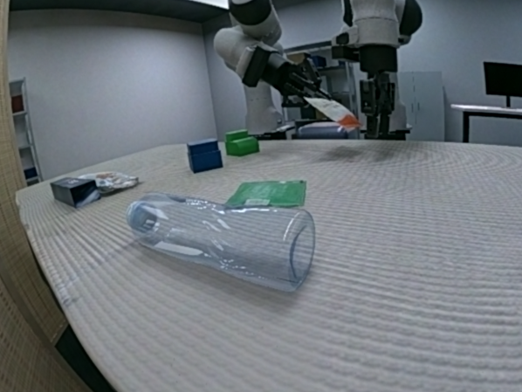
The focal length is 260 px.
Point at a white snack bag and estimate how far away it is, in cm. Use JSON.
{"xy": [109, 183], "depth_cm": 45.2}
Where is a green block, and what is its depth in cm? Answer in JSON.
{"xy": [250, 145], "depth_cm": 63.9}
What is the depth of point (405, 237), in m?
0.186
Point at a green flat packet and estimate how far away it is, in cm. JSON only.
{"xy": [258, 196], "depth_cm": 32.5}
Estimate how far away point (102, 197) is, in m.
0.438
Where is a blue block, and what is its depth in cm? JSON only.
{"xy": [198, 153], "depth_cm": 51.4}
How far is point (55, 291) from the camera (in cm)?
17.1
